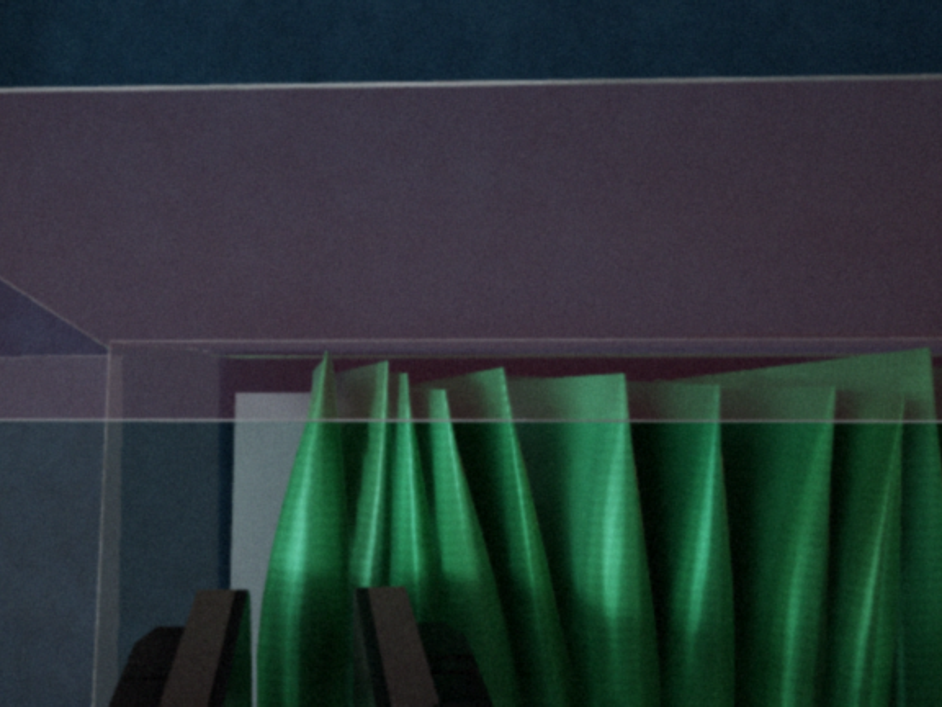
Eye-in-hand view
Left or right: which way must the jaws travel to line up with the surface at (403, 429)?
Right.
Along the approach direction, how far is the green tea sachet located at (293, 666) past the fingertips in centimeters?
~1.1 cm.
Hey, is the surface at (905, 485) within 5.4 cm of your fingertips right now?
Nope.
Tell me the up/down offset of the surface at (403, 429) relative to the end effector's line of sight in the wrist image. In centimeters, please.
Up: 2.9 cm.
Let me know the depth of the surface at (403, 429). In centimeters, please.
~16.0 cm.
